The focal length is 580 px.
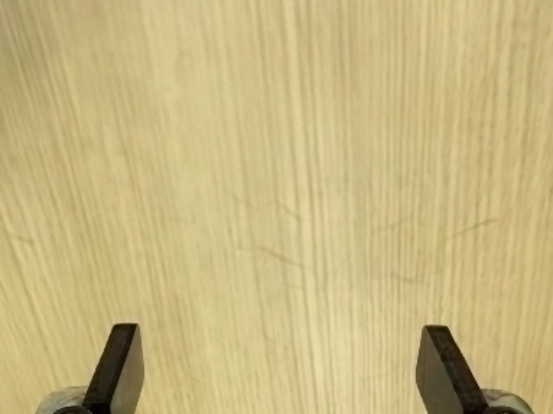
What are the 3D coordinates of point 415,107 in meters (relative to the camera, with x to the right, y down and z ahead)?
(0.056, -0.040, 0.239)

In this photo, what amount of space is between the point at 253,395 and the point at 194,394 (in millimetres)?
31

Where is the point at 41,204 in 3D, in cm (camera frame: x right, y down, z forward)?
(-10.2, -0.1, 24.7)

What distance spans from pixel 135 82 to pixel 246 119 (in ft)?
0.151

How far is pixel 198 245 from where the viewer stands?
0.259m

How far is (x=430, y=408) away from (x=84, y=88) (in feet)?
0.566

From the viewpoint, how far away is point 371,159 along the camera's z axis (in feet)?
0.811

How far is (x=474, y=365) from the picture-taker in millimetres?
294

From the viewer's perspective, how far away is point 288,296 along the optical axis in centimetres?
27.2

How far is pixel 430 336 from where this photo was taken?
16.3 cm

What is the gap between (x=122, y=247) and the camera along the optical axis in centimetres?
25.8

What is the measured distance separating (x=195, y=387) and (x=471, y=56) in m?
0.201

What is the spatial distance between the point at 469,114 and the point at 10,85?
0.605ft

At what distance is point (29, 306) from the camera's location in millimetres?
267

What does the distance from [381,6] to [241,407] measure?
204 millimetres

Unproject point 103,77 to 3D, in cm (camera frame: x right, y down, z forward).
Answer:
(-6.8, -5.1, 22.8)

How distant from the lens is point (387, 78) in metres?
0.234

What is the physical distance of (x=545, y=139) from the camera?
0.812 feet
